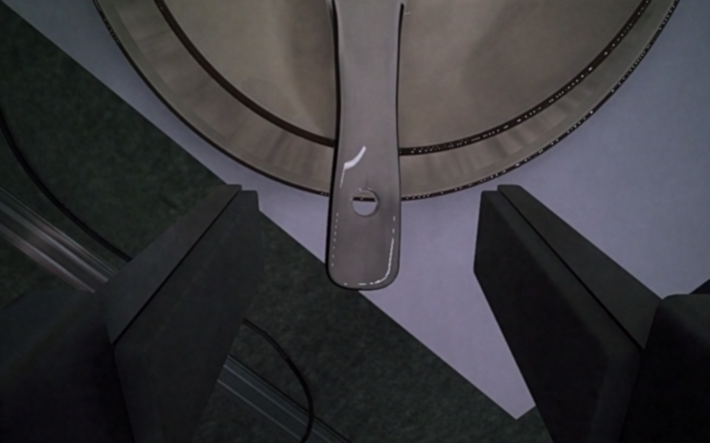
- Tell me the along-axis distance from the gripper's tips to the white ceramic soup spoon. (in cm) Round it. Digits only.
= 2
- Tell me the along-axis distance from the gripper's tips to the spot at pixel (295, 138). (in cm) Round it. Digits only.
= 8
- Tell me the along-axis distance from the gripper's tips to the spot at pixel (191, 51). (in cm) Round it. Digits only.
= 2
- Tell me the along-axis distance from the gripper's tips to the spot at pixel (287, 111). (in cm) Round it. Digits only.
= 3
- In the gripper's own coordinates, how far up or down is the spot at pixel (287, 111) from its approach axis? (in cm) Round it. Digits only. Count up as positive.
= 2
